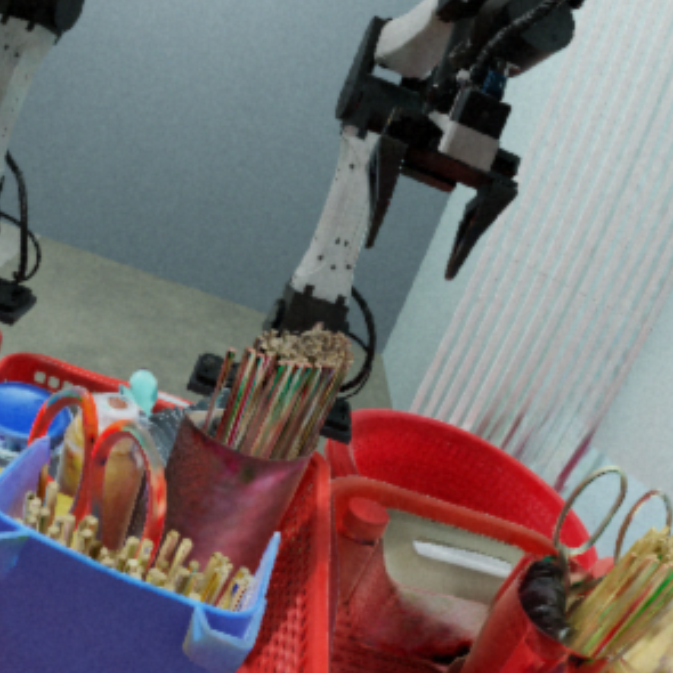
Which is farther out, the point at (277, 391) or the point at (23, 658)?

When the point at (277, 391) and the point at (23, 658) are compared by camera distance, the farther is the point at (277, 391).

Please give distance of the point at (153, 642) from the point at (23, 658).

A string stretched from the point at (153, 642) to the point at (23, 658) would measure 67 mm.

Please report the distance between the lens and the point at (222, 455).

The distance from the camera to the point at (222, 455) comes out to 491 mm.

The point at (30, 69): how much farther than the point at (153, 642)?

In this image, the point at (30, 69) is behind the point at (153, 642) by roughly 509 mm.

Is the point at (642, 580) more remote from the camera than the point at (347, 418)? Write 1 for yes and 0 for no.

0

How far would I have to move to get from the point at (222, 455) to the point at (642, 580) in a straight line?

Measured point to point, the point at (222, 455) and the point at (642, 580) are 311 mm apart.

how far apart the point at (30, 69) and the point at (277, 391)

The point at (30, 69) and the point at (277, 391) are 551 mm apart.

